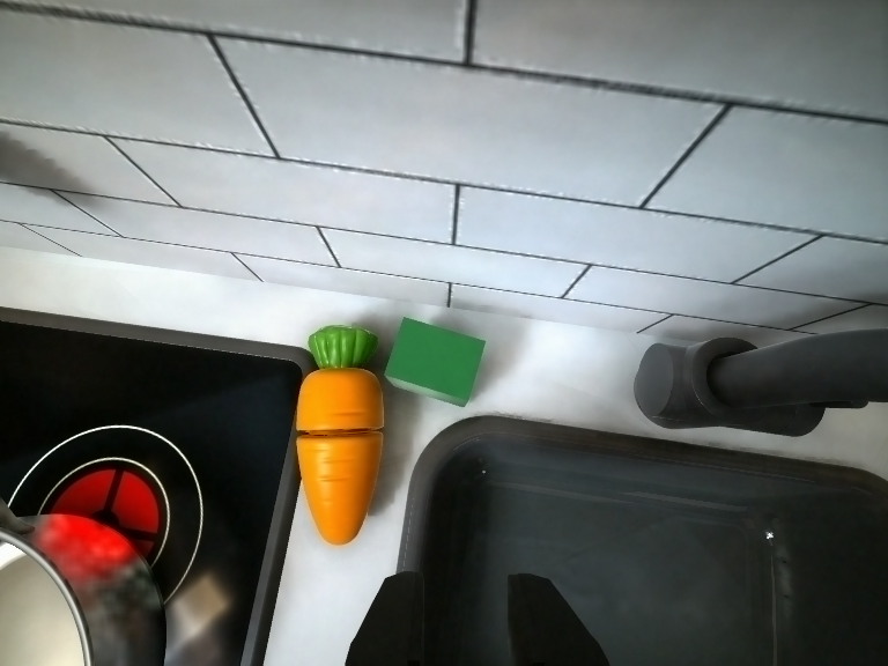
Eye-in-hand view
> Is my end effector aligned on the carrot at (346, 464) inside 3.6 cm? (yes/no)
no
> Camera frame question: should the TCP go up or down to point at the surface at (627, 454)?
up
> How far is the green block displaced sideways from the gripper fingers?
left: 1.5 cm
